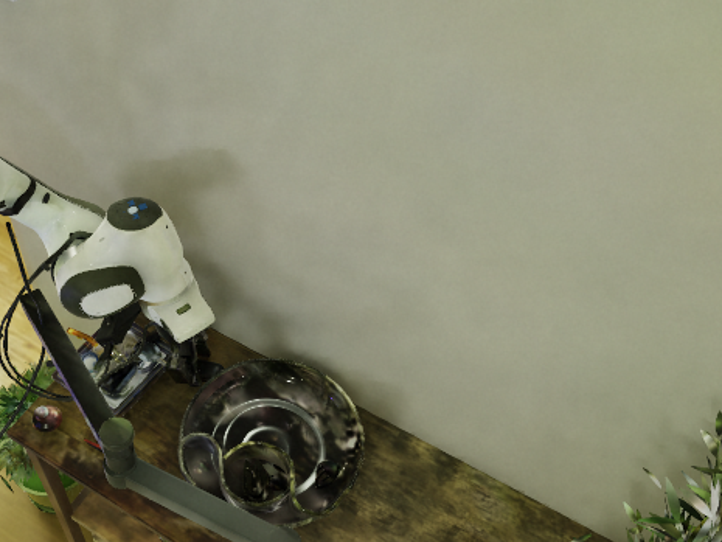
Need the farther of the round tray at pixel (274, 398) and the spot at (406, 236) from the camera. -> the round tray at pixel (274, 398)
Depth estimate for the spot at (165, 174), please. Use millimetres. -> 1056 millimetres
Say which is nearer to the lens: the spot at (183, 305) or the spot at (586, 52). -> the spot at (586, 52)
